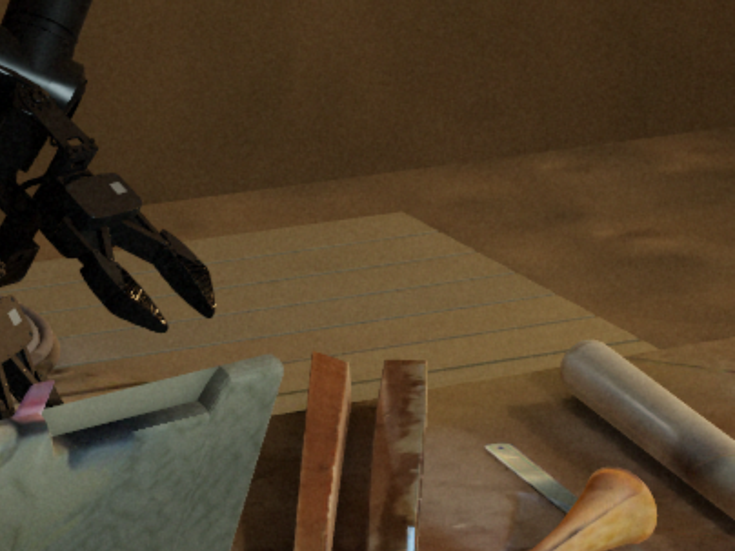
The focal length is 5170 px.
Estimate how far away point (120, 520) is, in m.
4.371
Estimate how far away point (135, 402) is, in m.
4.330
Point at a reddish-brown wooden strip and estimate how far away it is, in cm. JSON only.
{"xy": [310, 537], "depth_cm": 471.4}
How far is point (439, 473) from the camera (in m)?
5.000
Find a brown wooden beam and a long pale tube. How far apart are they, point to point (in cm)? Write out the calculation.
Brown wooden beam: at (406, 464), depth ≈ 487.4 cm
Long pale tube: at (681, 435), depth ≈ 496.7 cm
Offset in the image plane ≈ 27.2 cm
Depth offset = 496.7 - 487.4 = 9.3 cm
Total distance = √(offset in the image plane² + depth offset²) = √(27.2² + 9.3²) = 28.7 cm
